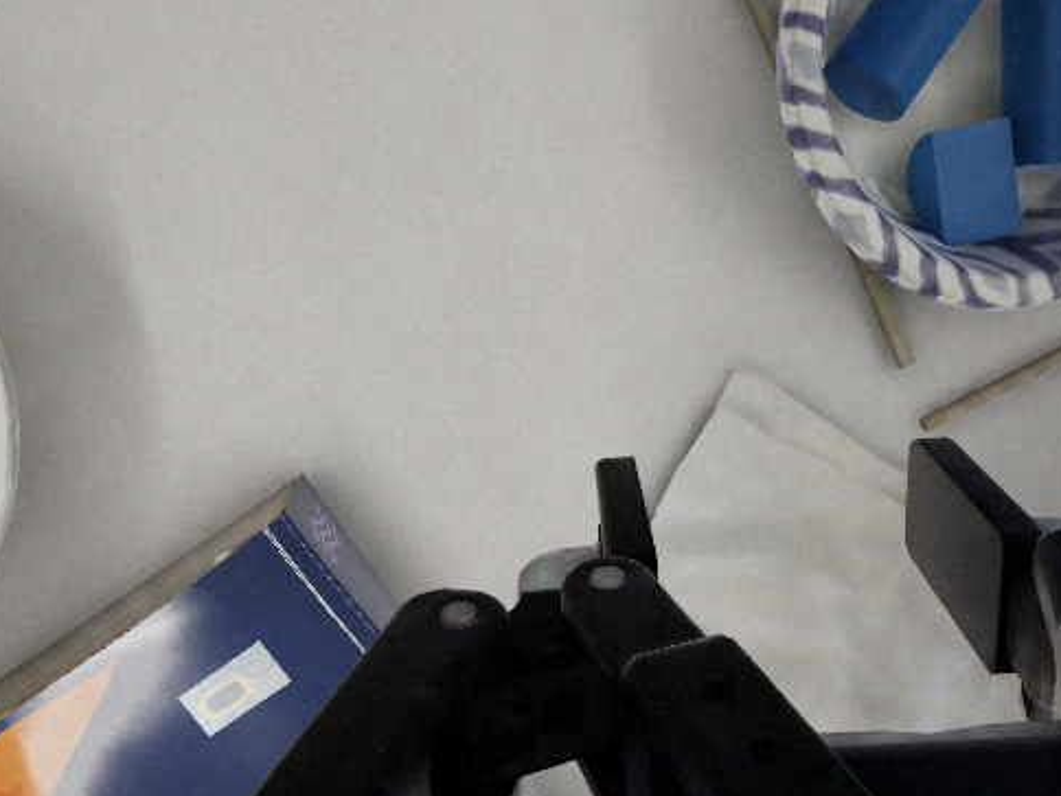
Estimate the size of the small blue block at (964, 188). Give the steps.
Physical span ≈ 3.8 cm
Edges: (953, 127), (974, 242)
Span in the image = √((974 - 953)² + (242 - 127)²) = 117 px
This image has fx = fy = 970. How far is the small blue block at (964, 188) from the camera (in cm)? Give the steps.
Depth = focal length × physical span / span in the image = 970 × 3.8 / 117 = 31.5 cm
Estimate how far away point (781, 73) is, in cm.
28.4
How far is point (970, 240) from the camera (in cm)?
31.6
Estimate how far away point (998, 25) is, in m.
0.333
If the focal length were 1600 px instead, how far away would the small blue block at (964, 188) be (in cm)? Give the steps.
Depth = focal length × physical span / span in the image = 1600 × 3.8 / 117 = 52.0 cm
